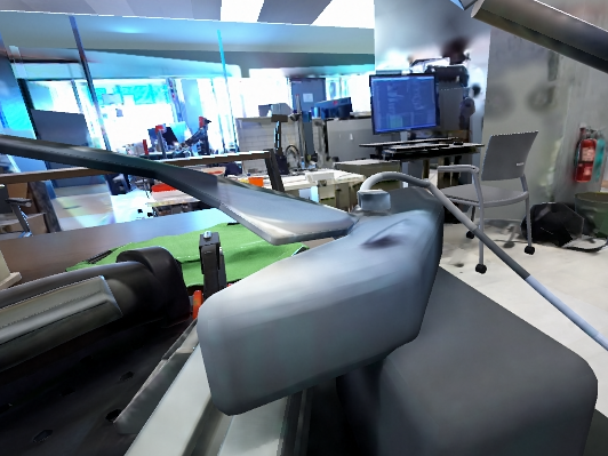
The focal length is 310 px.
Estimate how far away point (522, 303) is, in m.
1.561
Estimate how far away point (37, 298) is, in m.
0.138
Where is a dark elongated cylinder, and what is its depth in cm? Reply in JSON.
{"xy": [103, 297], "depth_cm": 14.9}
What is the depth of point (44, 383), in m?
0.159
